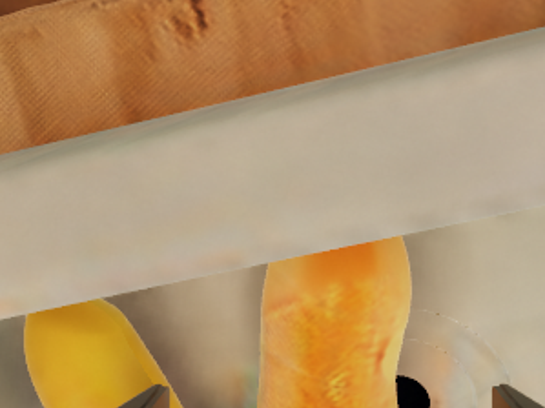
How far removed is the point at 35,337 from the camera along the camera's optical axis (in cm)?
19.3

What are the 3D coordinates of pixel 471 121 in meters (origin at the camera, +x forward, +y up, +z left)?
(0.133, 0.013, -0.031)

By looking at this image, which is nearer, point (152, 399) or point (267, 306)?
point (152, 399)

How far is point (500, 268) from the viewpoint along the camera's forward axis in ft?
0.68

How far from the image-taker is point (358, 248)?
0.598 ft

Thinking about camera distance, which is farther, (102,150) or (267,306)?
(267,306)

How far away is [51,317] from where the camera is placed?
19.2cm

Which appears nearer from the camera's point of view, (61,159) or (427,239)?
(61,159)

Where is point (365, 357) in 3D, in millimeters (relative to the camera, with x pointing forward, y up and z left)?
(193, -35, -21)

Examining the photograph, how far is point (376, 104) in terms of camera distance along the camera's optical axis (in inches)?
5.23

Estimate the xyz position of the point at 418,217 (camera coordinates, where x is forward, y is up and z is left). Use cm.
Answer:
(14.0, -0.2, -2.4)

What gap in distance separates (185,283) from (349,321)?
0.05 meters

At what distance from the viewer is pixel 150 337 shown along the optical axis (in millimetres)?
221

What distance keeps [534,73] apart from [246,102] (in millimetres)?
47

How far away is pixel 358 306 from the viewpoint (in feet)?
0.61

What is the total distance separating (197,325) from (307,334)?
0.04m

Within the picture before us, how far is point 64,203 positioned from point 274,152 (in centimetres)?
3.6

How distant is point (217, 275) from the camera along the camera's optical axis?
0.21m

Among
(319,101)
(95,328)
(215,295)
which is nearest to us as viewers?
(319,101)

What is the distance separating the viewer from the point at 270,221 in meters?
0.14

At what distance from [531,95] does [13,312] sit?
0.314ft

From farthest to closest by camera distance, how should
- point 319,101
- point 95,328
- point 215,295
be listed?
point 215,295, point 95,328, point 319,101

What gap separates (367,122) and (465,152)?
1.7 cm
